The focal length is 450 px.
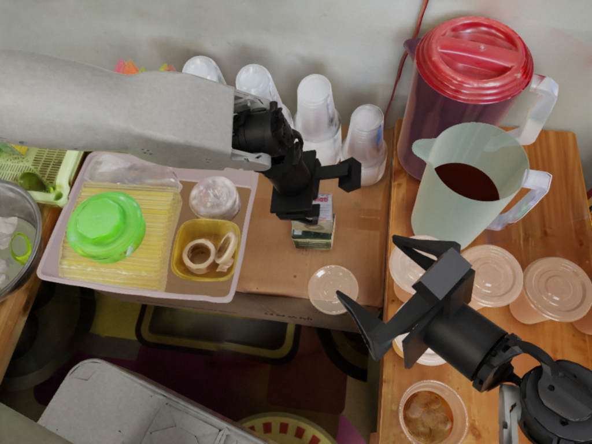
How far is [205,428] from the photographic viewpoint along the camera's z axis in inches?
30.52

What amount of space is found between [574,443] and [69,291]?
1148mm

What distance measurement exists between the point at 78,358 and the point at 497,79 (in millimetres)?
1071

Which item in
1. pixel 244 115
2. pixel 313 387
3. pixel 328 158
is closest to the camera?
pixel 244 115

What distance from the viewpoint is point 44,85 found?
470mm

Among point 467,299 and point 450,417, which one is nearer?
point 467,299

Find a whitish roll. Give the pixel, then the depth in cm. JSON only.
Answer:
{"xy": [224, 261], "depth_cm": 82.3}

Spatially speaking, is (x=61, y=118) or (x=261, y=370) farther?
(x=261, y=370)

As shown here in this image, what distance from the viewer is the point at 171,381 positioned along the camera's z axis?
1.056 metres

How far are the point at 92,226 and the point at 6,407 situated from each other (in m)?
0.433

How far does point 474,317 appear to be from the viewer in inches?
16.47

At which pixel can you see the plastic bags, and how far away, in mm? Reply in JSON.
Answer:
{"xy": [117, 169], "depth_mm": 912}

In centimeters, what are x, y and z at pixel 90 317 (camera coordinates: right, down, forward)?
(-51.7, 24.1, 113.3)

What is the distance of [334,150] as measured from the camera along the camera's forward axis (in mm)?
889

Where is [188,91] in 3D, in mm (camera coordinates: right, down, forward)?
(-125, -152, 525)

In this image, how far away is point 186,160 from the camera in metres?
0.558

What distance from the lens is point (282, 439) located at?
99.2cm

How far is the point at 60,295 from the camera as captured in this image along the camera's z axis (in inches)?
45.76

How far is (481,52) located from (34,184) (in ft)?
2.866

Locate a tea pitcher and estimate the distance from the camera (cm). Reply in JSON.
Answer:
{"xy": [480, 167], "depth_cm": 73.5}
